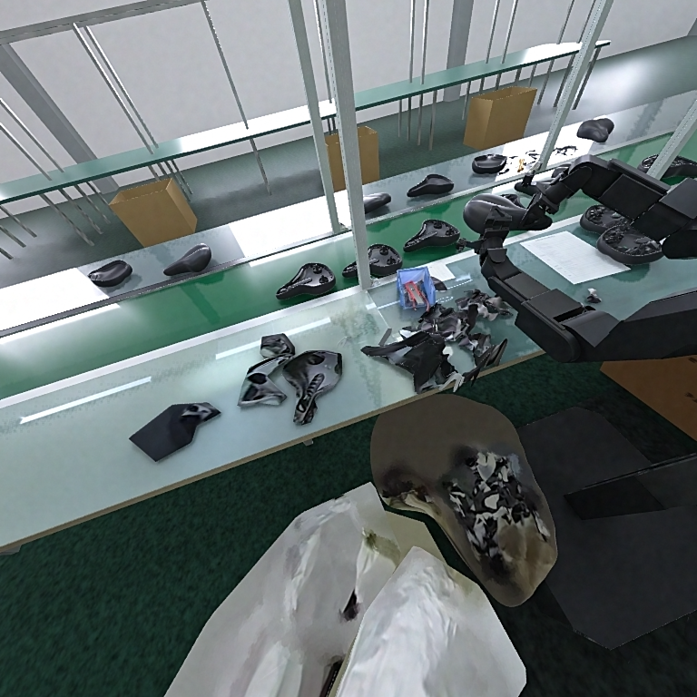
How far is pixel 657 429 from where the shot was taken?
122.1 centimetres

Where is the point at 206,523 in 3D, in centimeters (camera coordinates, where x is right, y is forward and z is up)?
(-72.1, 125.9, -88.7)

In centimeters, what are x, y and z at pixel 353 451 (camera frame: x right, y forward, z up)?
(2.8, 137.0, -56.9)

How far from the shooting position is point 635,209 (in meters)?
0.628

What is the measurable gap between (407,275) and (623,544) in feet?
3.825

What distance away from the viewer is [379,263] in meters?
1.070

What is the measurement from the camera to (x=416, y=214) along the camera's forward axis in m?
1.374

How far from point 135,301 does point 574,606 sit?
6.852ft

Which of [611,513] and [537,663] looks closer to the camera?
[611,513]

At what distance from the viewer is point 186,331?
3.419 feet

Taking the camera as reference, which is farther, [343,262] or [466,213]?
[343,262]

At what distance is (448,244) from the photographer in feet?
3.643

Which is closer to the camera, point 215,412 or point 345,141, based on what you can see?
point 345,141

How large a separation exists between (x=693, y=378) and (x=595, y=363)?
23.15 inches

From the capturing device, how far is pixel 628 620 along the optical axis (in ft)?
2.385

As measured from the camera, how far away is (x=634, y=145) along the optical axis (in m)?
1.507

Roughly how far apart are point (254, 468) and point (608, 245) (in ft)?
6.169
